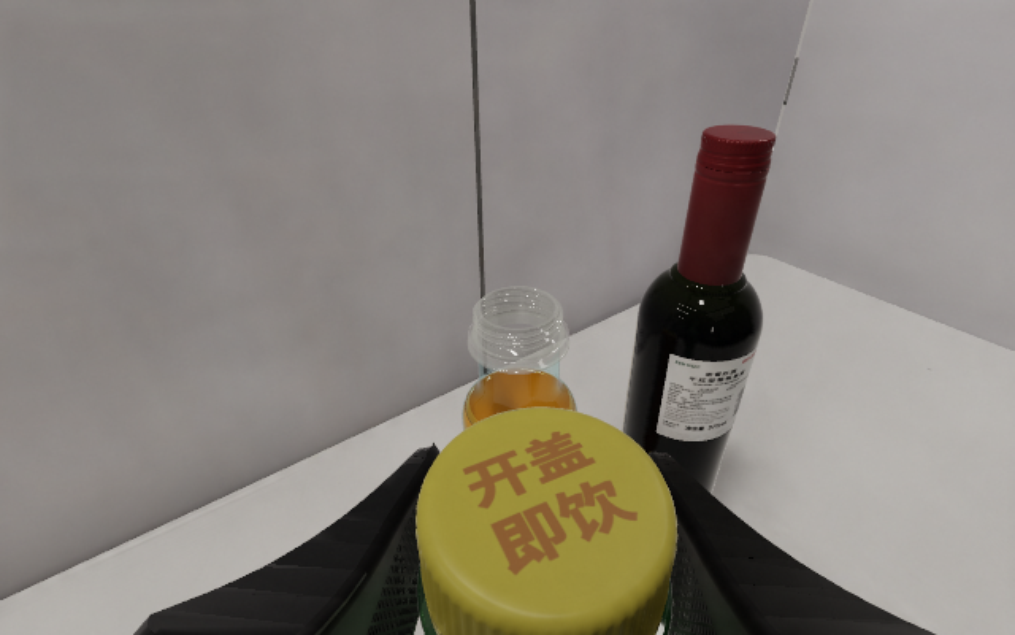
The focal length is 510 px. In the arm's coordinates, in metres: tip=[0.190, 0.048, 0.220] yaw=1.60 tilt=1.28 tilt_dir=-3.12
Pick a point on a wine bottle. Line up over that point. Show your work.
Wine bottle: at (711, 361)
Spot straight below the gripper: below the image
Offset right in the image: about 0.083 m
Offset up in the image: about 0.115 m
Image right, in the arm's axes = (cos(yaw), sin(yaw)) = (cos(1.60), sin(1.60)) = (-0.029, 1.000)
Image up, in the arm's axes = (-sin(yaw), cos(yaw)) = (-1.000, -0.029)
Move = offset right * image right + offset up * image up = 0.083 * (-0.029, 1.000) + 0.115 * (-1.000, -0.029) = (-0.117, 0.080) m
New position = tip + move = (0.190, 0.048) + (-0.117, 0.080) = (0.073, 0.128) m
Distance to move = sqrt((-0.117)^2 + 0.080^2) = 0.142 m
Lined up before moving (within 0.02 m)? 0.142 >= 0.02, so no
